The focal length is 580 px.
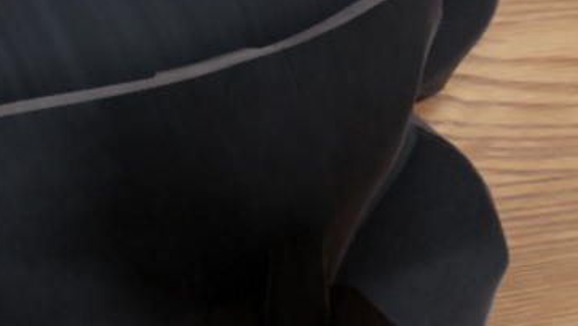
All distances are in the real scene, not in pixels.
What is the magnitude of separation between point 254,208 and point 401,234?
1.82 inches

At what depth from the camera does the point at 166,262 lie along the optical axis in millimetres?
91

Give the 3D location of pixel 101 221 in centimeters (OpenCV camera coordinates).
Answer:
(-2.7, 0.9, 8.5)

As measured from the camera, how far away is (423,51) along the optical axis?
10.8cm

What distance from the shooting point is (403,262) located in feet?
0.403

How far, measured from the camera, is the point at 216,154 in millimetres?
84

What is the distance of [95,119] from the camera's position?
81 mm

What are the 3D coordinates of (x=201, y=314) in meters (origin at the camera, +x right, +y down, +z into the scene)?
(-0.015, 0.026, 0.101)

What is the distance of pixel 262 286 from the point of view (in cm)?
9.4

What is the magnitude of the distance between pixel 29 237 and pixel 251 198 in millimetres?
32

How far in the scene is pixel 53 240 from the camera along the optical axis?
0.282 ft

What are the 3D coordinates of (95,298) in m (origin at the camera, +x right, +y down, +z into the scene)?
(-0.031, 0.022, 0.093)

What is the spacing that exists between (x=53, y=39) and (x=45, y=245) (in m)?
0.034

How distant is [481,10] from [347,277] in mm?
91

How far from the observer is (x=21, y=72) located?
9.7 cm

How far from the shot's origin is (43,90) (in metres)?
0.098

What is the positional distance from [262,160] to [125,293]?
32mm

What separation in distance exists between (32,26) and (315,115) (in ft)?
0.159
